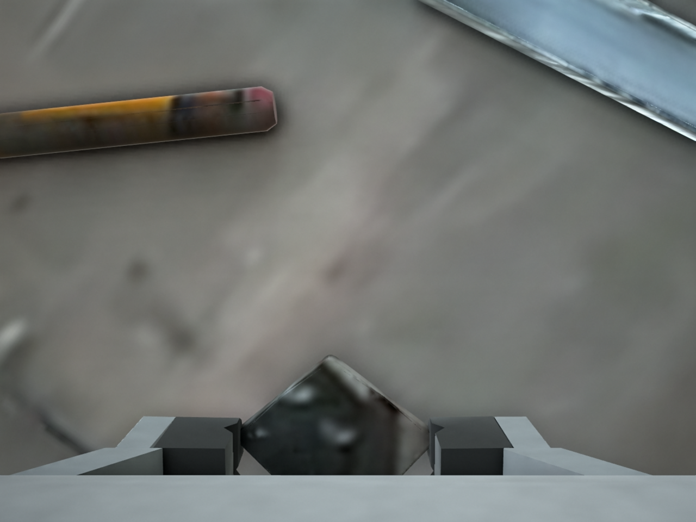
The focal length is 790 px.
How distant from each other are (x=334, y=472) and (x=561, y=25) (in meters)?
0.09

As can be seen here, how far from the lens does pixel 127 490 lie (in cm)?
6.3

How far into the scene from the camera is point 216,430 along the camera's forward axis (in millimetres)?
110

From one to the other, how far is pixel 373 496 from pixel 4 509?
2.8 centimetres

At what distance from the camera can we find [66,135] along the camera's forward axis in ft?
0.48

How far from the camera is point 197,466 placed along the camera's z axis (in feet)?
0.34

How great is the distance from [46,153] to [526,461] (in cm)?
10.5

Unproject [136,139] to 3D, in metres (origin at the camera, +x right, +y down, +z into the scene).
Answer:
(-0.039, -0.023, 0.147)

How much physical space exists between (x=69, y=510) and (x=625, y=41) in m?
0.13

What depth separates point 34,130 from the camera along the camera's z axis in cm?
14.5

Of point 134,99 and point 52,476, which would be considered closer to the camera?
point 52,476

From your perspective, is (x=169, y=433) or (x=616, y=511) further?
(x=169, y=433)

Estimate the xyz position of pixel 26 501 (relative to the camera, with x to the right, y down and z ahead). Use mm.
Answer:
(-25, 19, 61)

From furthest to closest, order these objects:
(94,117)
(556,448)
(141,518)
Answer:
(94,117), (556,448), (141,518)

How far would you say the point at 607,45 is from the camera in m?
0.15

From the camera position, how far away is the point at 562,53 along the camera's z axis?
149 millimetres

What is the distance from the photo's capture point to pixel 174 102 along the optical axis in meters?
0.14
